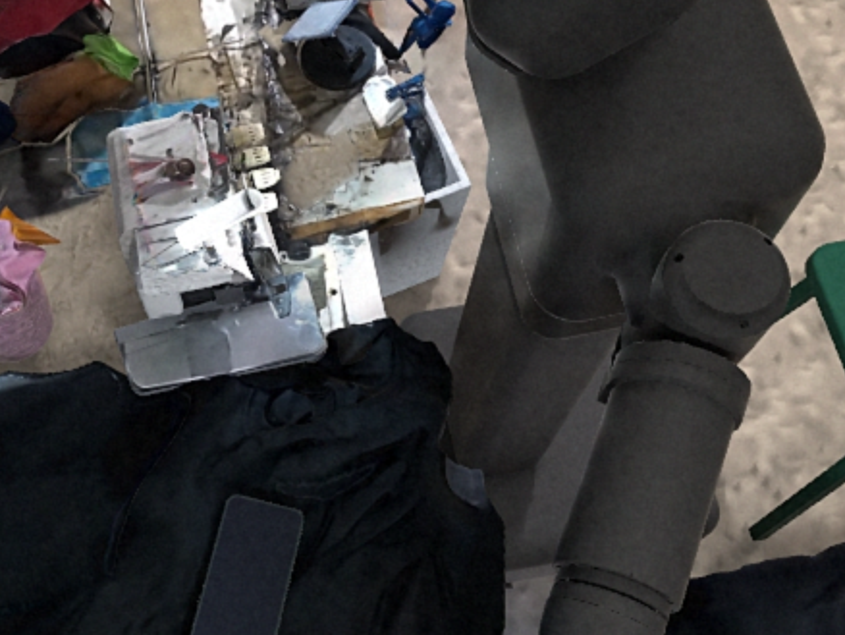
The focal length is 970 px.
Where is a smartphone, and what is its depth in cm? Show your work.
Position in the image: (269, 543)
Endpoints: (206, 573), (287, 593)
Size in the image = √((287 - 206)² + (593 - 573)²) = 83 px
True size ≈ 7.9 cm
Distance from the camera = focal length · true size / size in the image = 970 · 7.9 / 83 = 92.3 cm
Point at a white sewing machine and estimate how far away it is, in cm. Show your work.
Position in the image: (217, 238)
Endpoints: (139, 123), (192, 306)
Size in the image = √((192 - 139)² + (306 - 123)²) = 191 px
True size ≈ 19.6 cm
Distance from the camera = focal length · true size / size in the image = 970 · 19.6 / 191 = 99.5 cm
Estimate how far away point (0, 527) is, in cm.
95.4
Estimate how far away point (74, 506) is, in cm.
97.7
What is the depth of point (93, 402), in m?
1.01
